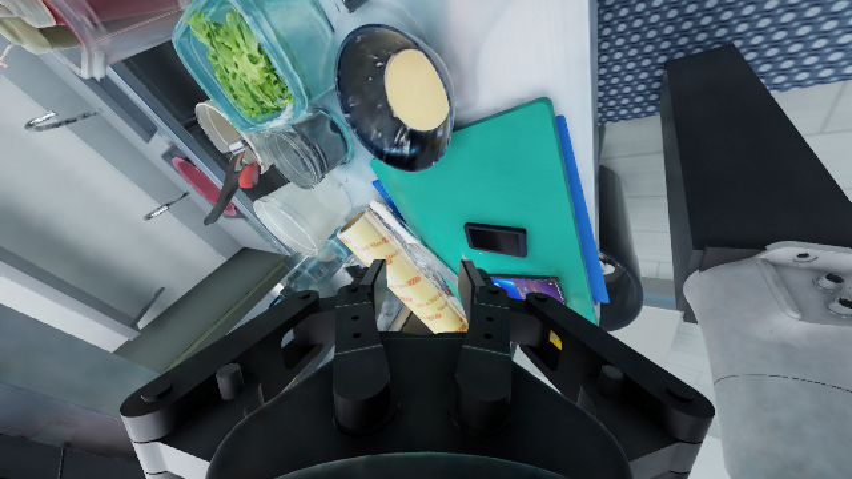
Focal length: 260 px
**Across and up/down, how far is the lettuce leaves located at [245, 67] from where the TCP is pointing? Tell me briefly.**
22.3 centimeters left and 18.3 centimeters up, then it's aligned.

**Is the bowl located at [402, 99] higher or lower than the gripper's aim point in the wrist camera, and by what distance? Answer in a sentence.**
Shift 15.6 centimeters up to line up.

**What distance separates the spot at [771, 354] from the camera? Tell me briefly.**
About 25.4 centimeters from the camera.

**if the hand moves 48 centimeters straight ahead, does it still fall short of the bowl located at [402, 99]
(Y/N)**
N

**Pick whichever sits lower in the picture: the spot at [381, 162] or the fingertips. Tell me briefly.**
The fingertips are lower in the picture.

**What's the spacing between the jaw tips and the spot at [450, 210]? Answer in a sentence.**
I'd put it at 33.9 centimeters.

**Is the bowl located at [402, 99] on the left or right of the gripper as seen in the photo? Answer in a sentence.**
The answer is left.

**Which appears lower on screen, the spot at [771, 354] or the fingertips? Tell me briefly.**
The spot at [771, 354] is lower in the picture.

